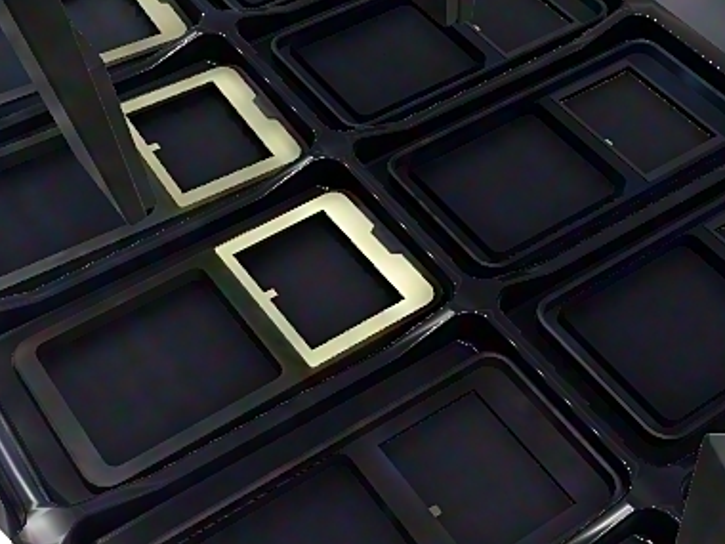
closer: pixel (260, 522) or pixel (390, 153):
pixel (260, 522)
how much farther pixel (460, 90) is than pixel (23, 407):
78 millimeters
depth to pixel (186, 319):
276 millimeters
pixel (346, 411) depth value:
262 millimeters
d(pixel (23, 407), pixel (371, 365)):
86 millimeters
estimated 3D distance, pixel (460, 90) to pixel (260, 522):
155 millimeters
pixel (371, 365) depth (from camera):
266 millimeters
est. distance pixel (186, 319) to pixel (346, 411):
49 millimeters
